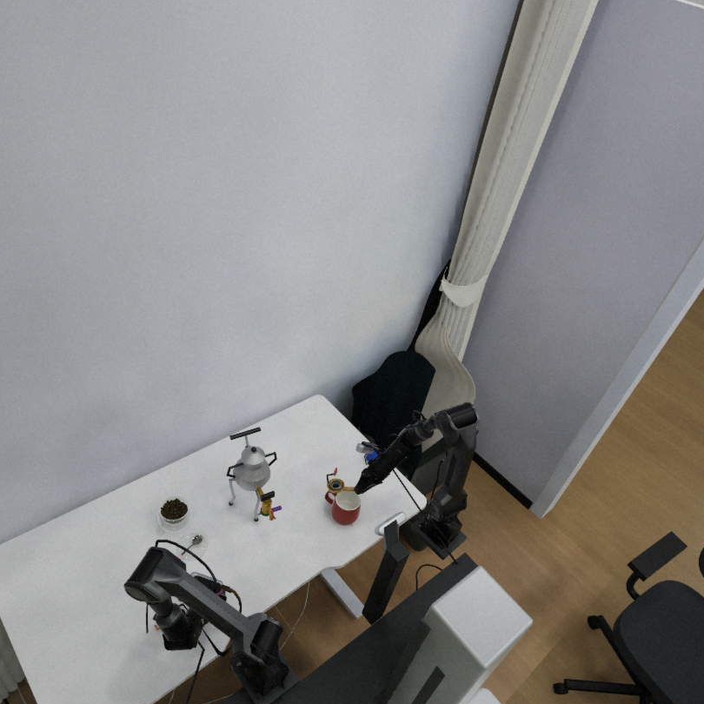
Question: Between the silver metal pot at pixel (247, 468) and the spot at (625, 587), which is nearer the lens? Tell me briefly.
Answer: The nearer one is the silver metal pot at pixel (247, 468).

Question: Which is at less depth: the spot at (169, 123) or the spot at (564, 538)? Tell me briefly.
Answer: Closer: the spot at (169, 123)

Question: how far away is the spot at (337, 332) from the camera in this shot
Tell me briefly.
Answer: Around 2.12 metres.

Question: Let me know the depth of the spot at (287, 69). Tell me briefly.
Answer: Somewhere near 1.34 metres.

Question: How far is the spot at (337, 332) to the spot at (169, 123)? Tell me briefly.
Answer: I get 1.04 metres.

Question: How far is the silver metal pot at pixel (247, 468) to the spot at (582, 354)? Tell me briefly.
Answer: Best guess: 1.51 metres.

